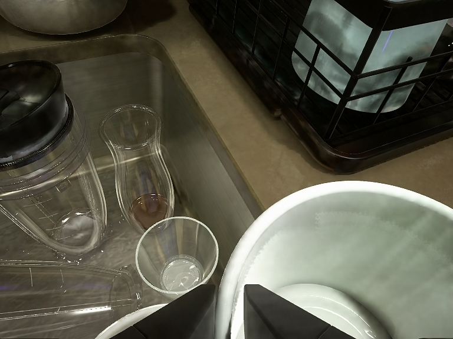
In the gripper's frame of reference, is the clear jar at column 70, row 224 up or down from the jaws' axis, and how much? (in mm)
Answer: Down by 29 millimeters
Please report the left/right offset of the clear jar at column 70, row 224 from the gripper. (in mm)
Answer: Left by 143 millimeters
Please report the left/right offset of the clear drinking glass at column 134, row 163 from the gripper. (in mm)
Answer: Left by 81 millimeters
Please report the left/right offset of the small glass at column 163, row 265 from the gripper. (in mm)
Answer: Left by 69 millimeters
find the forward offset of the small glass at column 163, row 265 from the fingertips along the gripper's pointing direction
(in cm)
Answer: 27.3 centimeters
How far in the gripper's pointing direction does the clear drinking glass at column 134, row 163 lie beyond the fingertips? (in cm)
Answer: 21.3 centimeters
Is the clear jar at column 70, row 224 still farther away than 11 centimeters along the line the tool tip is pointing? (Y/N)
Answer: Y
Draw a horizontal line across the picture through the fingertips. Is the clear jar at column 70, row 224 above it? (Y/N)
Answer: Y
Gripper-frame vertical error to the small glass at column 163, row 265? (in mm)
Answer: Down by 86 millimeters
